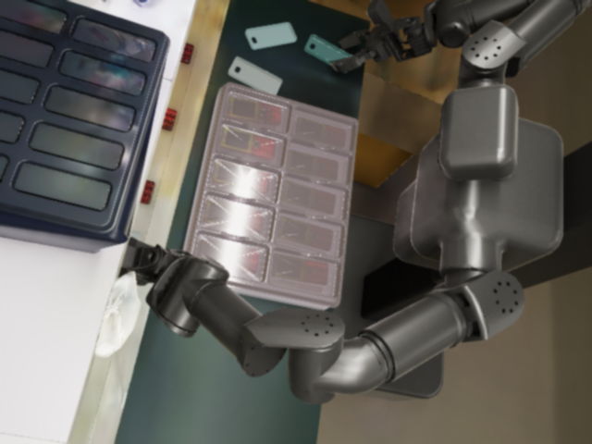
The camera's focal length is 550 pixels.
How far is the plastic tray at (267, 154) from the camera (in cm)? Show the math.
True size ≈ 35.6 cm
Opposite edges: (201, 178), (349, 210)
Size in the image = sqrt((349 - 201)^2 + (210 - 178)^2) = 151 px
Depth = focal length * true size / size in the image = 550 * 35.6 / 151 = 129.7 cm
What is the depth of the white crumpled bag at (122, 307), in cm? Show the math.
True size ≈ 12.4 cm
Opposite edges: (108, 356), (134, 271)
Size in the image = sqrt((134 - 108)^2 + (356 - 271)^2) = 89 px
Depth = focal length * true size / size in the image = 550 * 12.4 / 89 = 76.6 cm
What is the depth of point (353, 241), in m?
1.88
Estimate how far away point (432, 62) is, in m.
2.13
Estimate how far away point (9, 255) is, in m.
0.74
